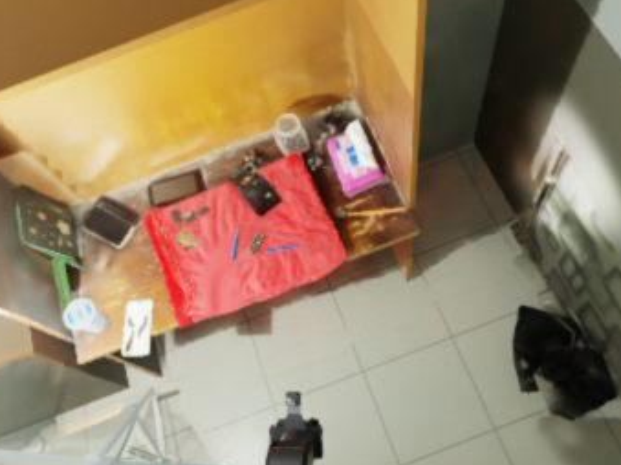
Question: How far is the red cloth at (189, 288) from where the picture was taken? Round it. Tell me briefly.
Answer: It's 1.3 m away.

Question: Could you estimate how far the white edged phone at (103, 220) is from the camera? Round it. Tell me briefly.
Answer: Somewhere near 1.5 m.

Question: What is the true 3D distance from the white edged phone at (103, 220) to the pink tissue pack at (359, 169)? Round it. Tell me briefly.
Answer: Close to 0.7 m.

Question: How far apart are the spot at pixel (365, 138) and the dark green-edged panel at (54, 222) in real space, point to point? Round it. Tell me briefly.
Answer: Estimated: 0.9 m.

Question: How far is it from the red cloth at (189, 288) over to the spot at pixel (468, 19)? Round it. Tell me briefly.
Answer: Close to 1.0 m.

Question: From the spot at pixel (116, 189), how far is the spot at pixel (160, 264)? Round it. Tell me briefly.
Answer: About 0.3 m apart.

